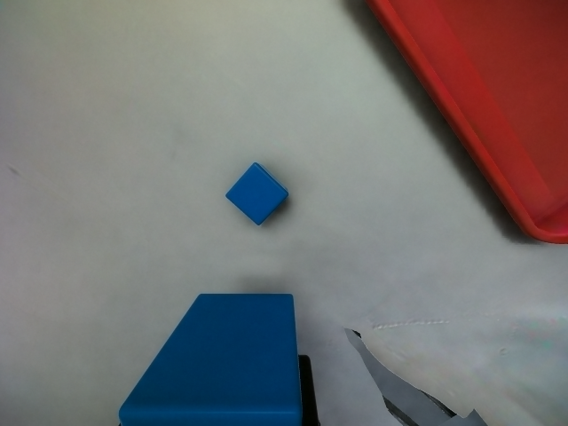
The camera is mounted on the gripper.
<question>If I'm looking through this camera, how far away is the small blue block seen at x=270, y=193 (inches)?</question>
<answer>That's 4.4 in.</answer>
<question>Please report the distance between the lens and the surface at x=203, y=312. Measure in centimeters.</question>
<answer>8.1 cm.</answer>
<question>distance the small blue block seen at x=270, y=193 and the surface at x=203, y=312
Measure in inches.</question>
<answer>Straight line: 2.8 in.</answer>
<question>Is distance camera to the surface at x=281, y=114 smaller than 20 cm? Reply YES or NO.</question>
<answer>YES</answer>
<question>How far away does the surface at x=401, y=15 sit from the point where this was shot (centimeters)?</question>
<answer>Around 11.4 cm.</answer>
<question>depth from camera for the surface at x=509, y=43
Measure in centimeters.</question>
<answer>Estimated at 11.7 cm.</answer>
